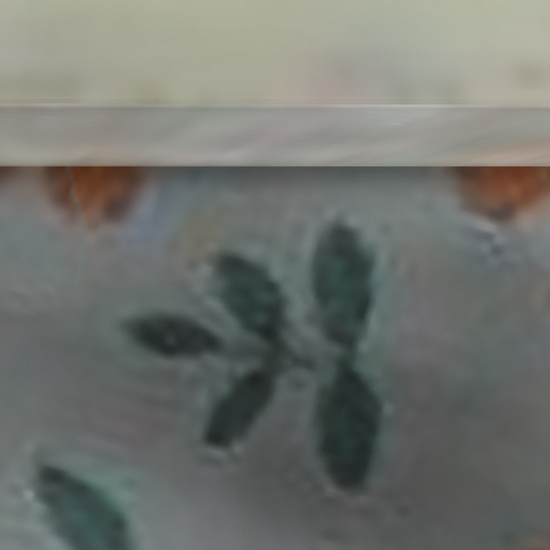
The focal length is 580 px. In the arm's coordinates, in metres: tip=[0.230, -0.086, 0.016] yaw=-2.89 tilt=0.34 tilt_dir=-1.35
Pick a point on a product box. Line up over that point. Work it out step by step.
Product box: pixel (299, 154)
Spot straight below the gripper: (330, 314)
Gap right in the picture ~ -0.006 m
Gap up in the picture ~ 0.032 m
Picture right, in the arm's axes = (cos(yaw), sin(yaw)) = (cos(-2.89), sin(-2.89)) = (-0.969, -0.249)
Picture up, in the arm's axes = (-sin(yaw), cos(yaw)) = (0.249, -0.969)
Move = gap right * picture right + gap up * picture up = -0.006 * (-0.969, -0.249) + 0.032 * (0.249, -0.969) = (0.014, -0.030) m
New position = tip + move = (0.230, -0.086) + (0.014, -0.030) = (0.244, -0.116) m
Distance to move = sqrt(0.014**2 + (-0.030)**2) = 0.033 m
Already lined up (within 0.02 m)? 0.033 >= 0.02, so no
